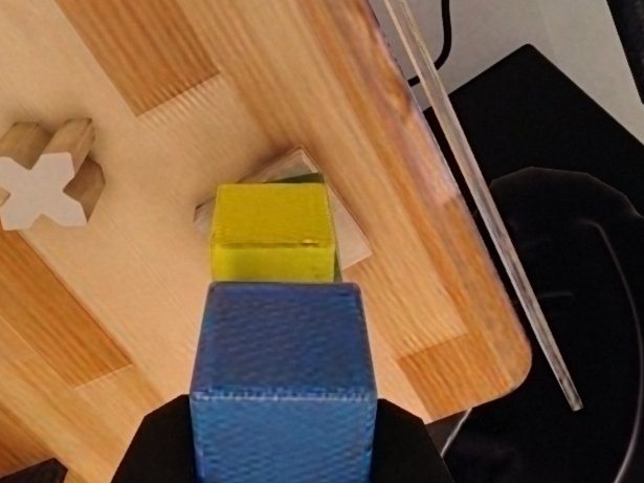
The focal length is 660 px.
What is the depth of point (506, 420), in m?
0.376
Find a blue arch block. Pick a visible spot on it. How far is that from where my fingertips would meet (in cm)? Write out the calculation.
Where the fingertips would meet: at (283, 435), depth ≈ 13.2 cm
Blue arch block: at (306, 373), depth ≈ 10.5 cm
Ahead = object depth − fingertip depth = 10.5 − 13.2 = -2.7 cm
Right of the fingertips ≈ 0.4 cm
Down from the fingertips ≈ -2.0 cm
Straight-line distance = √(ahead² + right² + down²) = √((-2.7)² + 0.4² + (-2.0)²) = 3.4 cm
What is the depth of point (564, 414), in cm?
35.7
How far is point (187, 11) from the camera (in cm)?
18.8
